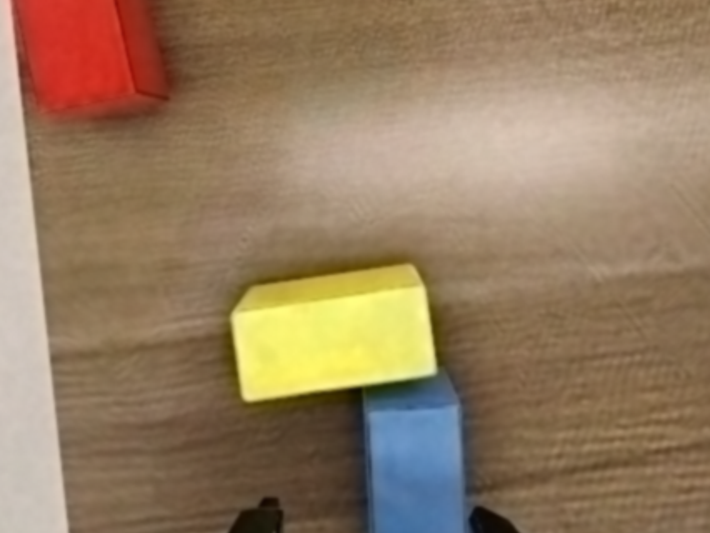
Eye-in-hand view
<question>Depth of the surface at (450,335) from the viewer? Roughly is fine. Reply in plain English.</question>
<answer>0.21 meters, roughly.</answer>
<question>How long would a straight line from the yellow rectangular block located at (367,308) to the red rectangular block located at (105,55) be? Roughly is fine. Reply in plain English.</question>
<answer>I get 0.11 meters.</answer>
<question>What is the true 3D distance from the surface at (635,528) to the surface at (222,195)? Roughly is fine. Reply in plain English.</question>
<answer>approx 0.19 meters</answer>
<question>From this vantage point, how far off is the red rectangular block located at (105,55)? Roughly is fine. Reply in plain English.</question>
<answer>Somewhere near 0.15 meters.</answer>
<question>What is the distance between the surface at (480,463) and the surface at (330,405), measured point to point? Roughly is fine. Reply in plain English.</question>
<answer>Approximately 0.06 meters.</answer>
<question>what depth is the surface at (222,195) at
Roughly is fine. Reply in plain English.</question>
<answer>Roughly 0.20 meters from the viewpoint.</answer>
